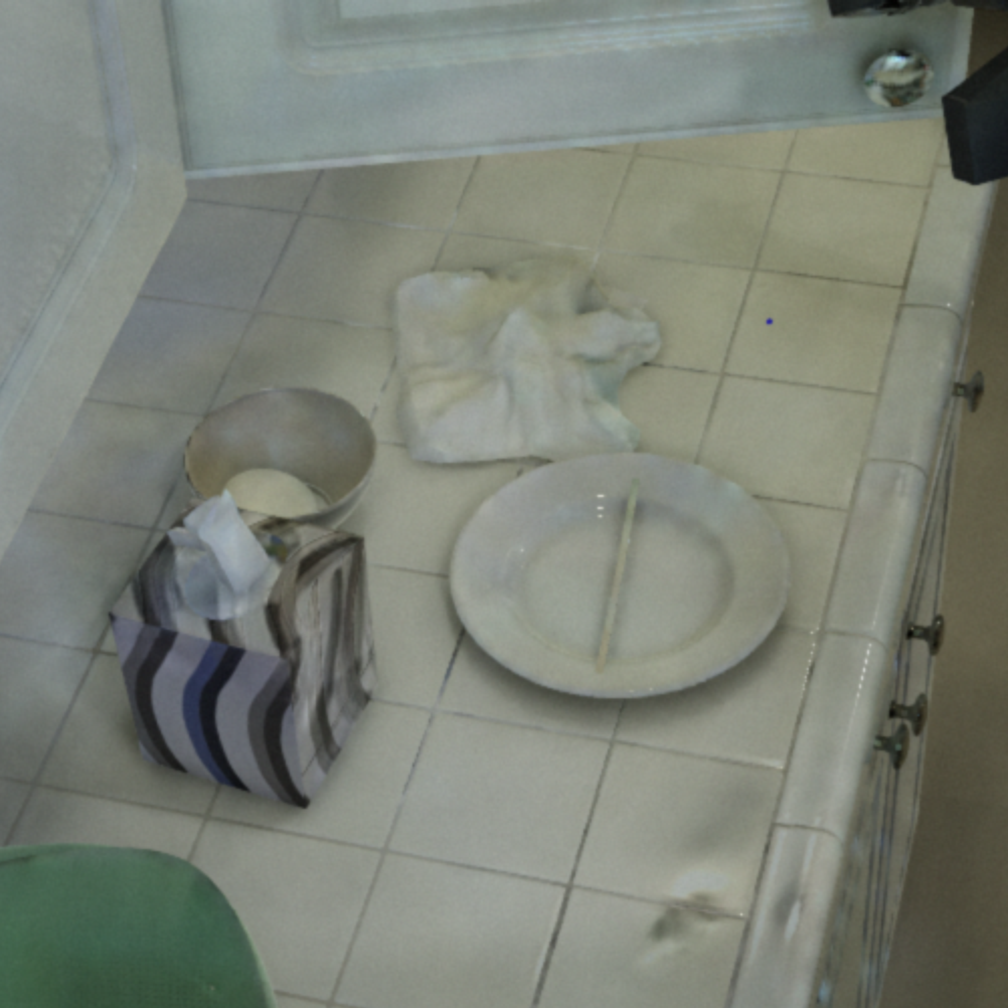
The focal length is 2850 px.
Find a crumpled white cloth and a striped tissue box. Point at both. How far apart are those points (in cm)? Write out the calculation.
Crumpled white cloth: at (540, 377), depth ~ 192.9 cm
Striped tissue box: at (258, 679), depth ~ 164.9 cm
Difference in the image plane ~ 27.4 cm
Depth difference = 192.9 - 164.9 = 28.0 cm
Distance = sqrt(difference in the image plane**2 + depth difference**2) = sqrt(27.4**2 + 28.0**2) = 39.2 cm
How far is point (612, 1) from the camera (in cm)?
130.0
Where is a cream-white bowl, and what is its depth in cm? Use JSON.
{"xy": [246, 429], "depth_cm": 188.9}
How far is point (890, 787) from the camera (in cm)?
219.7
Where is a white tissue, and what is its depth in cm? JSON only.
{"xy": [236, 544], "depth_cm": 164.9}
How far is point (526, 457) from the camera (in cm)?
190.1
